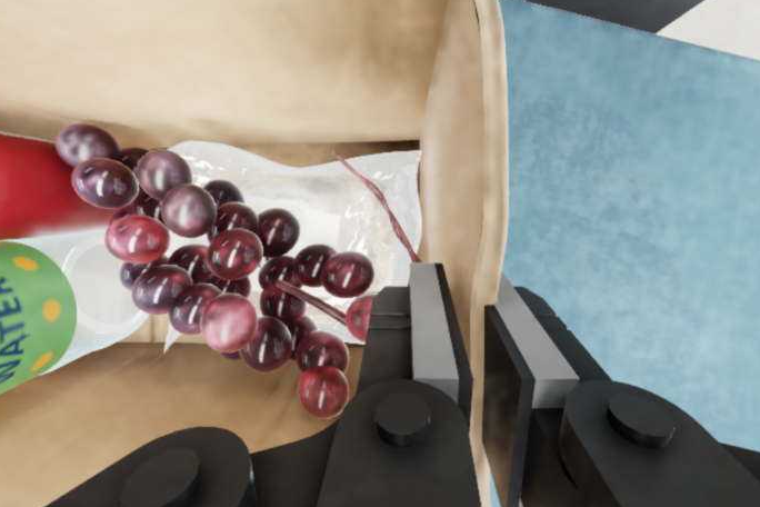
I need to know whether the grapes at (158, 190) is less than 0.08 metres from the hand's fingertips. no
